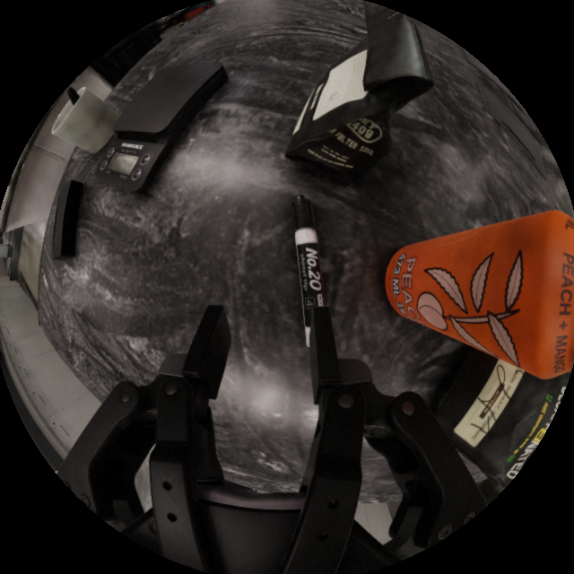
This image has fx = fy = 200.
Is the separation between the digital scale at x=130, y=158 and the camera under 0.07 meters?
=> nope
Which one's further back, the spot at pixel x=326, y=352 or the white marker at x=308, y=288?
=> the white marker at x=308, y=288
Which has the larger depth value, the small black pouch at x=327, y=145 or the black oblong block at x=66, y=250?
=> the black oblong block
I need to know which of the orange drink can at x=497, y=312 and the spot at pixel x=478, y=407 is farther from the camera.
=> the spot at pixel x=478, y=407
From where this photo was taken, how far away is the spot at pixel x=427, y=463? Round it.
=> 0.03 meters
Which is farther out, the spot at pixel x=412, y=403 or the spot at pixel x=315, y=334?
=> the spot at pixel x=315, y=334
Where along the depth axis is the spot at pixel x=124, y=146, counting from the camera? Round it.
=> 0.16 meters
